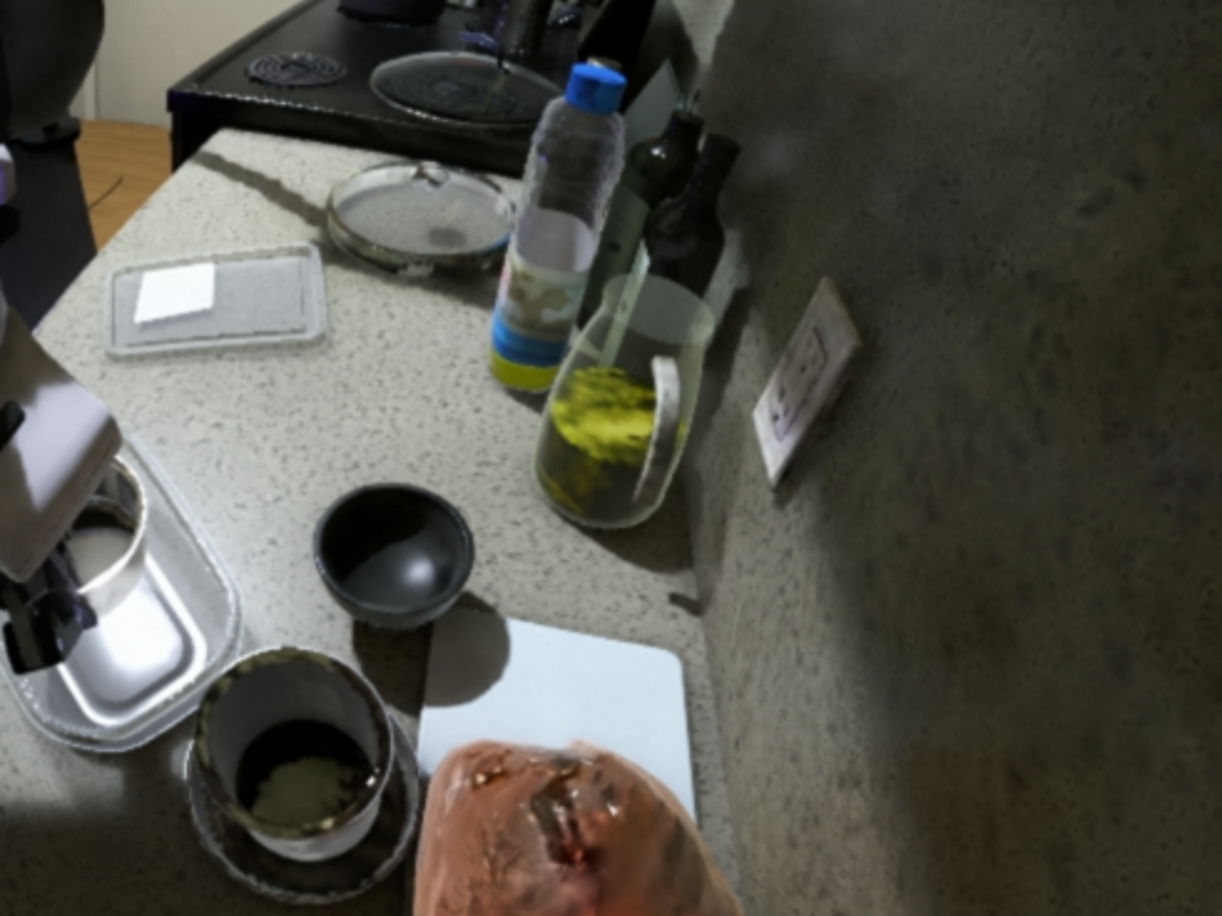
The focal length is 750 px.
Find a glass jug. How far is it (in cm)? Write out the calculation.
Position in the image: (635, 439)
Opposite edges: (582, 522), (663, 279)
Size in the image = sqrt((663 - 582)^2 + (522 - 279)^2) = 256 px
Physical size: about 18.9 cm
Depth = focal length * physical size / size in the image = 750 * 18.9 / 256 = 55.4 cm
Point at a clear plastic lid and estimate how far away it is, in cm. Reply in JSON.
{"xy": [262, 299], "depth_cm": 60.6}
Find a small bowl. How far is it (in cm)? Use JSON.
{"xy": [396, 548], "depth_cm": 45.6}
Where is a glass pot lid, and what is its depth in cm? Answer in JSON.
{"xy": [441, 237], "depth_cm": 73.1}
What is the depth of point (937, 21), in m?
0.358
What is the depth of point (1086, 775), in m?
0.200
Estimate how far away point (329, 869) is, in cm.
32.2
